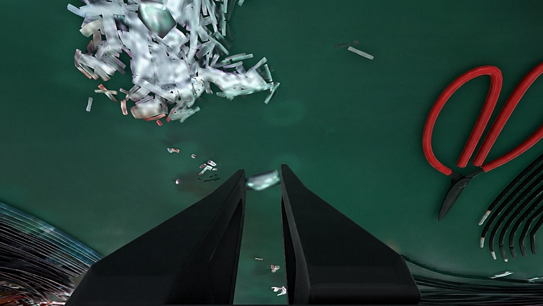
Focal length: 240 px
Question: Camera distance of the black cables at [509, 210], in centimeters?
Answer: about 20 centimeters

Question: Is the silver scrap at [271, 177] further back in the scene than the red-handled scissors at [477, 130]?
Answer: no

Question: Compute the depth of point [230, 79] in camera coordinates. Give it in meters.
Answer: about 0.13 meters

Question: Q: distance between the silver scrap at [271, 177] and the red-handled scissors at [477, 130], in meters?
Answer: about 0.14 meters

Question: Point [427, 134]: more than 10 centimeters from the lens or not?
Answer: yes

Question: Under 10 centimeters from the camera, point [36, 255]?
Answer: no

